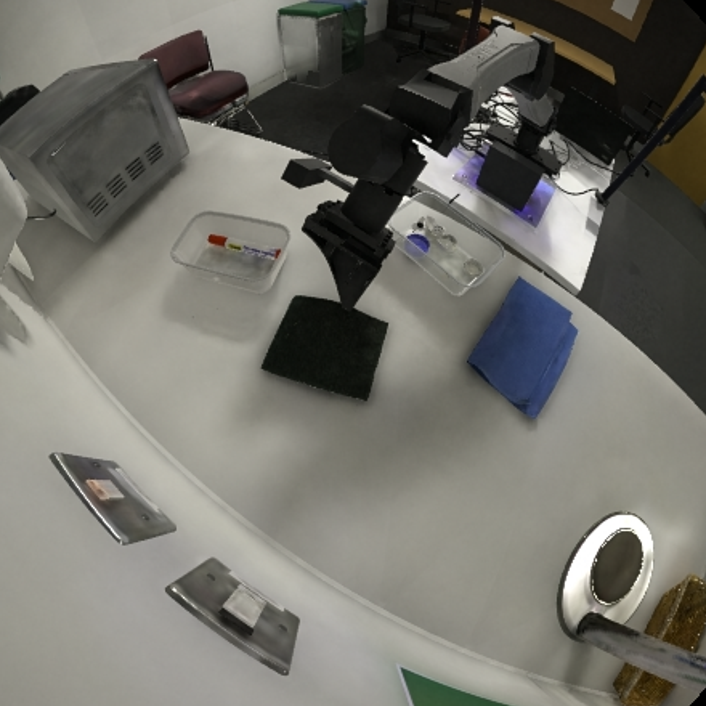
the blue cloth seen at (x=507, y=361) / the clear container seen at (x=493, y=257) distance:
16.5 cm
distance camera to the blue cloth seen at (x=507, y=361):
45.8 cm
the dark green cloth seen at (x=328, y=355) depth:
44.2 cm
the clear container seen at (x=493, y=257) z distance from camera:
49.6 cm
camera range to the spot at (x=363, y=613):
30.8 cm
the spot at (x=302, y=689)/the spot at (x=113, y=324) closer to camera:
the spot at (x=302, y=689)
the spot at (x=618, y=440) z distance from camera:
42.8 cm
